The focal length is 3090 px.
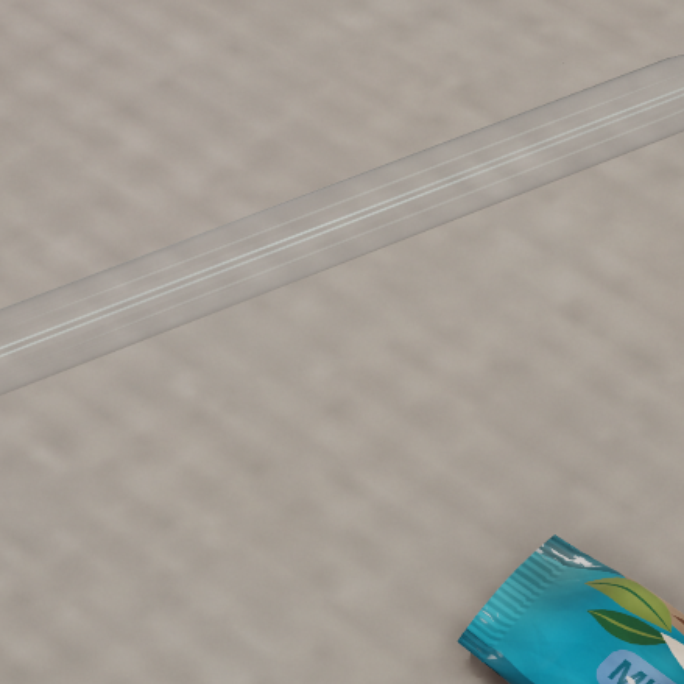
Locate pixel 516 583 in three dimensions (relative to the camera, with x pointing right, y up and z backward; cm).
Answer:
(2.4, -3.3, -42.1)

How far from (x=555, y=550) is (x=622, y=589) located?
0.01 metres

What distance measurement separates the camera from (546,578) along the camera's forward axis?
1.383 feet

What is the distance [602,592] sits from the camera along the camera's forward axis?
0.41m

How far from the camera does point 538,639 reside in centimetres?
41.0

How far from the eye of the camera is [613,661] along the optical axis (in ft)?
1.33

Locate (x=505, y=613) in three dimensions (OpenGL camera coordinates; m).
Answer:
(0.022, -0.037, -0.417)

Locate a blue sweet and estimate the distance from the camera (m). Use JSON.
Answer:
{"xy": [594, 676], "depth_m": 0.403}

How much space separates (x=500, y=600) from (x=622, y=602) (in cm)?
1.7

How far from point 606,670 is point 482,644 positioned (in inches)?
0.74

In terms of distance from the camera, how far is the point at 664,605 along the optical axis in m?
0.41

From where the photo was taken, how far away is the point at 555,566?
0.42m

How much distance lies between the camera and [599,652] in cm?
40.6

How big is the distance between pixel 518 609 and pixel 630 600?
1.6 cm

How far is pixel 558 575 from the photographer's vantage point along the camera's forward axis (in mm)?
421
